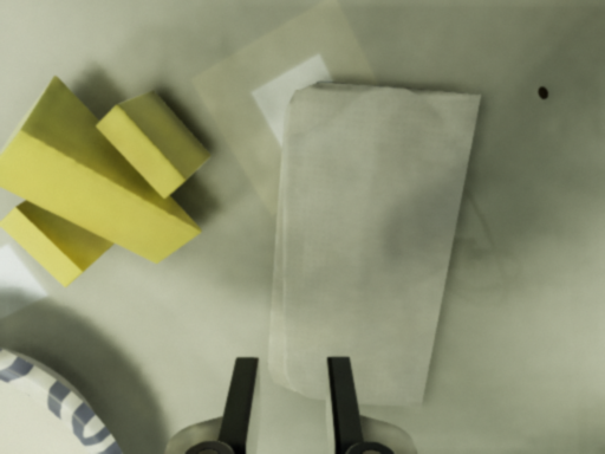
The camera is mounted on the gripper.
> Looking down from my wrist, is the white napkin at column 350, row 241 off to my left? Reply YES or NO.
NO
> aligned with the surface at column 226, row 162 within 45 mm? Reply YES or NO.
NO
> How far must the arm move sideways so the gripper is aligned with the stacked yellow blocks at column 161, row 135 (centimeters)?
left: 4.2
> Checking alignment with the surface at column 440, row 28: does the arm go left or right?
right
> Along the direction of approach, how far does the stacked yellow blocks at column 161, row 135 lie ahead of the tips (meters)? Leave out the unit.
0.031
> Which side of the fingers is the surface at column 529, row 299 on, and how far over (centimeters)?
right: 8.8
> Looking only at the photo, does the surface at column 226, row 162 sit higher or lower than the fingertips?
higher
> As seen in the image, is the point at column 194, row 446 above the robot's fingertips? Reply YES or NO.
NO
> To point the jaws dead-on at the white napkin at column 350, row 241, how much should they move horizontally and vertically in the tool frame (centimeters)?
right: 2.0; up: 3.0
